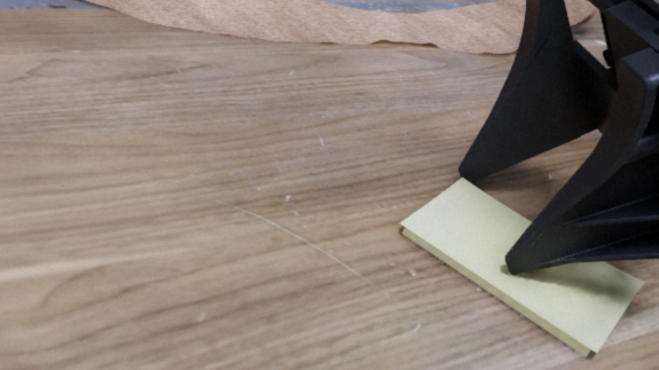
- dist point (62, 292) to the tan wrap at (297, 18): 35 centimetres
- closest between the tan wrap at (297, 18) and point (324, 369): Point (324, 369)
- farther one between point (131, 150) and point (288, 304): Point (131, 150)
